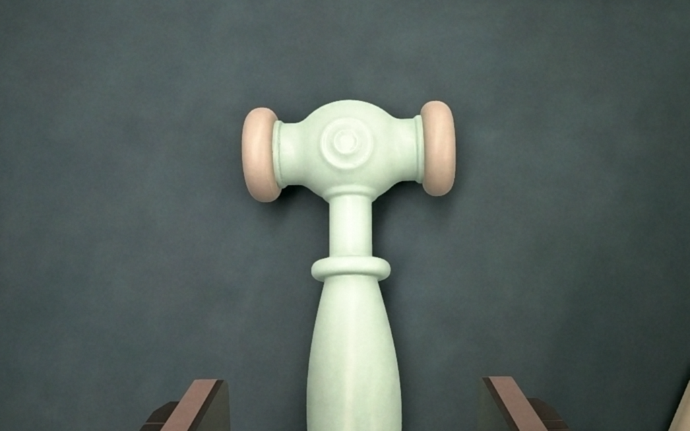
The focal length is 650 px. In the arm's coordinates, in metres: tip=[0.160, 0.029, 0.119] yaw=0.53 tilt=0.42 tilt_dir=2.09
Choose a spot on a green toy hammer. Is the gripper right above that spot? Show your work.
Green toy hammer: at (352, 380)
Spot straight below the gripper: (353, 419)
Error right in the image: about 0.000 m
Error up in the image: about 0.012 m
Image right, in the arm's axes = (cos(yaw), sin(yaw)) = (cos(0.53), sin(0.53)) = (0.863, 0.506)
Image up, in the arm's axes = (-sin(yaw), cos(yaw)) = (-0.506, 0.863)
Move = error right * image right + error up * image up = 0.000 * (0.863, 0.506) + 0.012 * (-0.506, 0.863) = (-0.006, 0.010) m
Target = tip + move = (0.160, 0.029) + (-0.006, 0.010) = (0.154, 0.039) m
Distance to move = sqrt((-0.006)^2 + 0.010^2) = 0.012 m
Lined up (within 0.02 m)? 0.012 < 0.02, so yes
